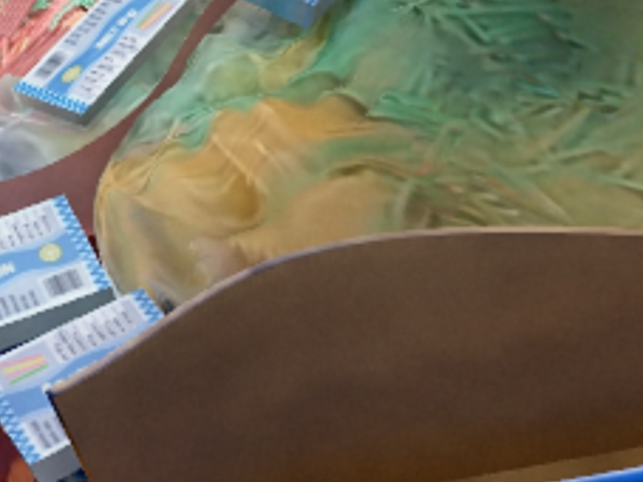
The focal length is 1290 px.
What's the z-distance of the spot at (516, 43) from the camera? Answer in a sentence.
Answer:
The distance from the camera to the spot at (516, 43) comes out to 71.7 cm.
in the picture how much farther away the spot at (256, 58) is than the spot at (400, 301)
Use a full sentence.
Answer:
The camera's distance to the spot at (256, 58) is greater than its distance to the spot at (400, 301) by 17.3 cm.
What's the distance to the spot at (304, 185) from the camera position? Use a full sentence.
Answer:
Seen from the camera, the spot at (304, 185) lies at a depth of 67.0 cm.
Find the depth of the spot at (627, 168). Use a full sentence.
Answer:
Looking through the camera, the spot at (627, 168) is about 67.2 cm away.
